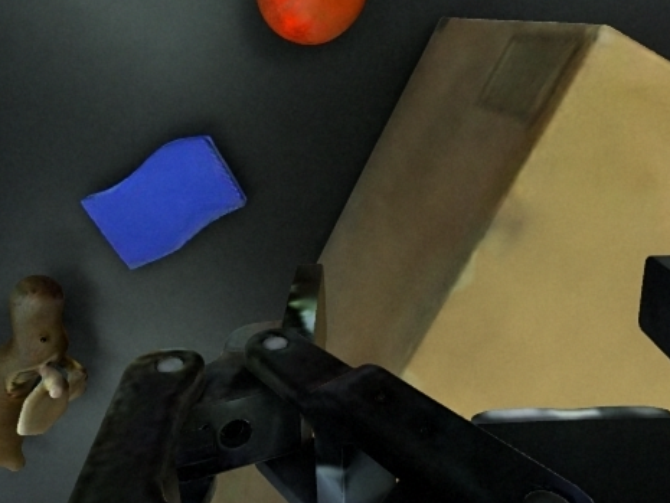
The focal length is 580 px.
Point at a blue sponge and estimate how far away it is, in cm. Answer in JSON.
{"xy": [166, 186], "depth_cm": 45.8}
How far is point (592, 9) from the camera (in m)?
0.457
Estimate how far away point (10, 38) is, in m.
0.438
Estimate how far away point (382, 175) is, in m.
0.410
